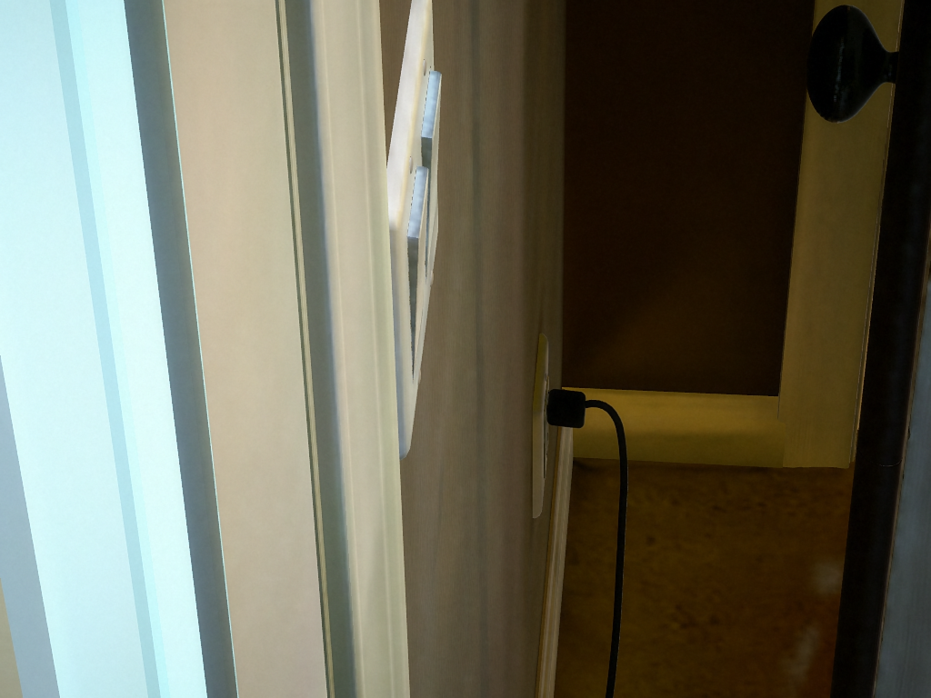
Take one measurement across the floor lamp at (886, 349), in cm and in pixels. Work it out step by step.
Actual span ≈ 2.1 cm
Opposite edges: (867, 347), (915, 352)
Span in the image = sqrt((915 - 867)^2 + (352 - 347)^2) = 48 px
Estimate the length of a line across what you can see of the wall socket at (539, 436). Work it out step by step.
Actual span ≈ 12.4 cm
Opposite edges: (539, 515), (541, 333)
Span in the image = sqrt((541 - 539)^2 + (515 - 333)^2) = 182 px
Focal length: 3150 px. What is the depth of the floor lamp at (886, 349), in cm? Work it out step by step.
Depth = focal length * actual span / span in the image = 3150 * 2.1 / 48 = 137.8 cm
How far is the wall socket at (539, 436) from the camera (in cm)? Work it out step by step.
Depth = focal length * actual span / span in the image = 3150 * 12.4 / 182 = 214.6 cm
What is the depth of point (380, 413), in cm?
87.5
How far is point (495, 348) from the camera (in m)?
1.585
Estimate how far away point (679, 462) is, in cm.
253.5
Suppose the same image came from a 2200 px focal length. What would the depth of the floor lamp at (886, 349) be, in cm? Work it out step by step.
Depth = focal length * actual span / span in the image = 2200 * 2.1 / 48 = 96.2 cm
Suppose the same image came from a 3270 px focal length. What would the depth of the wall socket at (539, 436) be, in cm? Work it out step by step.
Depth = focal length * actual span / span in the image = 3270 * 12.4 / 182 = 222.8 cm
